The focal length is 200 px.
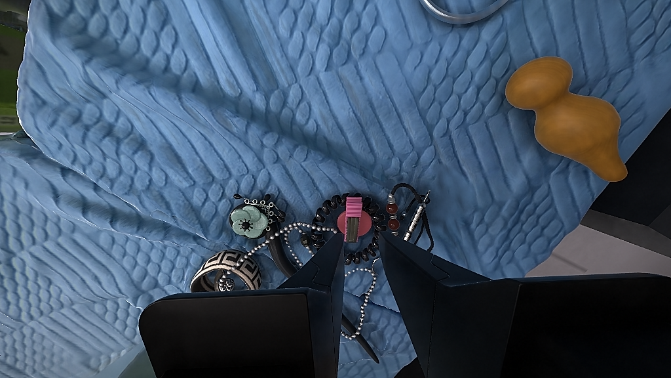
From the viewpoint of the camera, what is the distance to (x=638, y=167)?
17.1 centimetres

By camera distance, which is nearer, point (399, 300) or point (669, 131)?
point (399, 300)

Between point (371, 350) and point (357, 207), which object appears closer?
point (357, 207)

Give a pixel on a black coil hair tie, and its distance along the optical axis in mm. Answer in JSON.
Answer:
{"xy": [358, 256], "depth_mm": 141}

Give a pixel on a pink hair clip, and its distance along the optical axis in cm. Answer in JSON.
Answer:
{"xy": [352, 225], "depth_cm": 13.5}

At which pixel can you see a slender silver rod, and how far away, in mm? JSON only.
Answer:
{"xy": [417, 215], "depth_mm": 131}

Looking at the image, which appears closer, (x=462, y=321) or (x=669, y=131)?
(x=462, y=321)

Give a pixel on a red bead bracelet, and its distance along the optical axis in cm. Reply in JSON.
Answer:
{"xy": [390, 209], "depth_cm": 13.0}

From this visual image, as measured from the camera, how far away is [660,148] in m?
0.16

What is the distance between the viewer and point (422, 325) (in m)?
0.06

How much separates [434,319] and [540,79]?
127 mm

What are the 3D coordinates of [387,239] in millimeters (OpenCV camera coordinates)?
(24, 23, 89)

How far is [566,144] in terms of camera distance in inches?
4.27

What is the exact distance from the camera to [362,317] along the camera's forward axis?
16.0cm

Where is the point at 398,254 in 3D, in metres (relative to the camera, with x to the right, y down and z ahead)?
(0.025, 0.026, 0.077)

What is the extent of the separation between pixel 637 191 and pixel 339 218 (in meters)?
0.26

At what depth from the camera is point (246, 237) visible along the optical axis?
0.449 feet

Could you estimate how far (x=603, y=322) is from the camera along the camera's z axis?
33 mm

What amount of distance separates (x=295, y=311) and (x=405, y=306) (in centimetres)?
5.9

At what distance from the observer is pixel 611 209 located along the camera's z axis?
17.5cm

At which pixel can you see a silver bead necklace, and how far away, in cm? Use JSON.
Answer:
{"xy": [306, 240], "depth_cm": 14.0}

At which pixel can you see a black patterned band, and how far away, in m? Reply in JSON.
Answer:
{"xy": [224, 259], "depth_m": 0.139}

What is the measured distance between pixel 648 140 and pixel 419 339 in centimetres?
28.5
